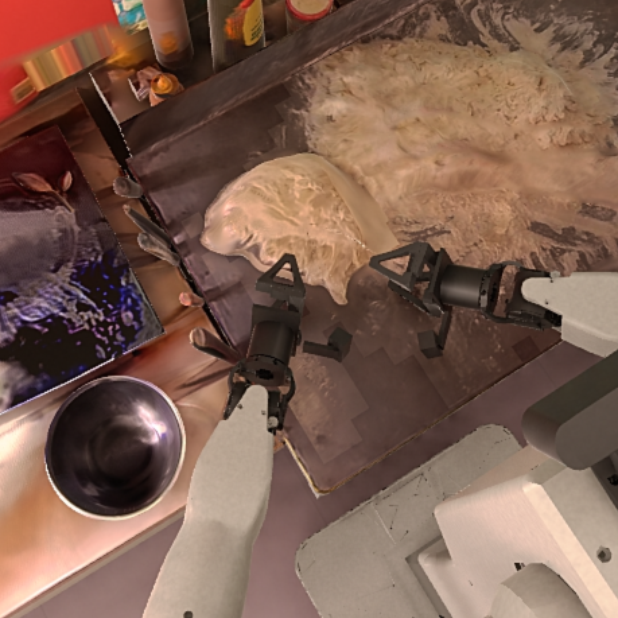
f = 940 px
**Tell me if the dark steel bowl at (103, 428) would slide into a 40 centimeters opening without touching the sides. Yes or no?**
yes

**How far off is the dark steel bowl at (103, 428) from whoever took this picture? Measure in cm. Digits only.**
133

